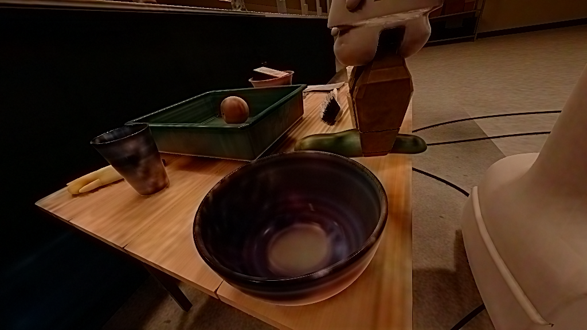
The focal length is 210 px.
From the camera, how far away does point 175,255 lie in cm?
23.0

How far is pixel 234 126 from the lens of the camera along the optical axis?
32.5cm

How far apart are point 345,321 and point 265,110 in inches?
12.36

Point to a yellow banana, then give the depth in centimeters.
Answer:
(77,186), 37.1 centimeters

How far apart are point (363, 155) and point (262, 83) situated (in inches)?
20.64

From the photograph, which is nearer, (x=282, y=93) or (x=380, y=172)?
(x=380, y=172)

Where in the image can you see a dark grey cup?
(144,156)

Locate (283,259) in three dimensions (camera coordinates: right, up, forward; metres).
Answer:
(-0.009, -0.087, 0.196)

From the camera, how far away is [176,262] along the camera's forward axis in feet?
0.725

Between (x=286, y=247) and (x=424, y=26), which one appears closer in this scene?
(x=424, y=26)

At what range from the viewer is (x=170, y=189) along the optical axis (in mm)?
345

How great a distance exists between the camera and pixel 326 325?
153mm

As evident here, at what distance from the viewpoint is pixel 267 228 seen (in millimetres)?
225

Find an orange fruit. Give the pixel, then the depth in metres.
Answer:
(240, 114), 0.518 metres

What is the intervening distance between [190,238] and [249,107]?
0.442 metres

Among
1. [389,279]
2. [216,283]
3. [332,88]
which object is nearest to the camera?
[389,279]

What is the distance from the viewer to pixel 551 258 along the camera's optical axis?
33.8 centimetres

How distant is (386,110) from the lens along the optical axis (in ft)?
0.626

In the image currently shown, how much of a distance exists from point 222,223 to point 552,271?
19.85 inches

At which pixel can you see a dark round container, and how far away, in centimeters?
(300, 222), 23.0 centimeters

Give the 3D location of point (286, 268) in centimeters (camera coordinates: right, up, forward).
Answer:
(-0.6, -9.2, 18.7)
